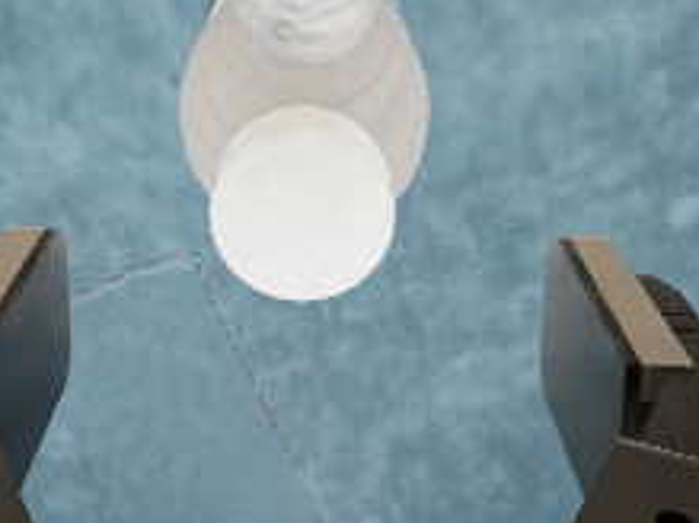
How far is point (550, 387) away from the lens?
0.154 m

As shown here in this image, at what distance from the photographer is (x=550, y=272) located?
0.501 feet

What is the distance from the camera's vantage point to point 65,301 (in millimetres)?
153

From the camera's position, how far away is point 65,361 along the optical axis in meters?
0.155

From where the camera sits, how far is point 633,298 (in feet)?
0.437

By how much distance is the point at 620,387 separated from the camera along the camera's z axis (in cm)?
12.1

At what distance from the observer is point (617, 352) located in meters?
0.122

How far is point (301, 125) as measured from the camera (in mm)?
190
